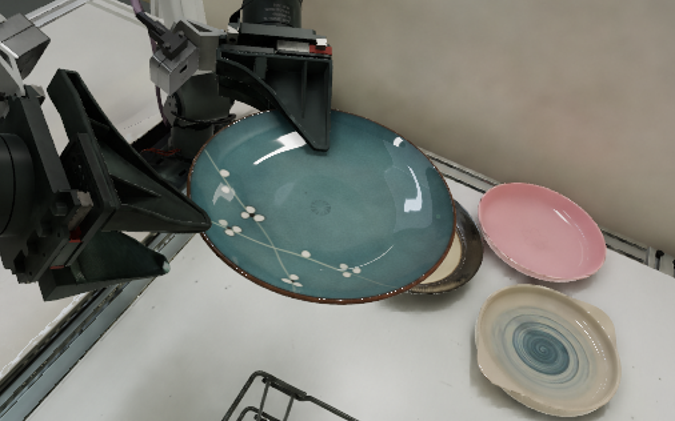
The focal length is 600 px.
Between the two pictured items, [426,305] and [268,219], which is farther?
[426,305]

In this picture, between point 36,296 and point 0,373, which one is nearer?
point 0,373

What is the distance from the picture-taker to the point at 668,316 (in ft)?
2.952

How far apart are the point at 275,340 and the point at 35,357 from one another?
279 millimetres

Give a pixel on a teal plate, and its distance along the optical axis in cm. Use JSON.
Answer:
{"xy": [279, 191], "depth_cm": 49.6}

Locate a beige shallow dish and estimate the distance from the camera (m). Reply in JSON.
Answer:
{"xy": [526, 349], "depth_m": 0.792}

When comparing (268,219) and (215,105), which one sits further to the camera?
(215,105)

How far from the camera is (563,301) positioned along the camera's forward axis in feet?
2.785

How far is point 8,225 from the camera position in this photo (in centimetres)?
31.2

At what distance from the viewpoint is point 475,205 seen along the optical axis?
990 mm

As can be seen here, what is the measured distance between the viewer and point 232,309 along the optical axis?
758 mm

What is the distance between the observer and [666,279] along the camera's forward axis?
0.955 metres

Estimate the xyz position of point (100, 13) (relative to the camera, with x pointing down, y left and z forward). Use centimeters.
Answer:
(-38.3, 46.1, 116.0)

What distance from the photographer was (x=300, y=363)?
0.724 m

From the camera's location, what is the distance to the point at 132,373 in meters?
0.672

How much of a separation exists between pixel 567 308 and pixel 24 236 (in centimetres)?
72.9

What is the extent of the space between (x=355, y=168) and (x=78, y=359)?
0.407 m

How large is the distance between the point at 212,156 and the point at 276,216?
7.4 cm

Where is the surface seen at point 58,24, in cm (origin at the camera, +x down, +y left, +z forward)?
(-34.7, 52.1, 110.7)

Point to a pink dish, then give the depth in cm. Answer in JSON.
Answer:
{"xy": [548, 227], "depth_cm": 98.0}
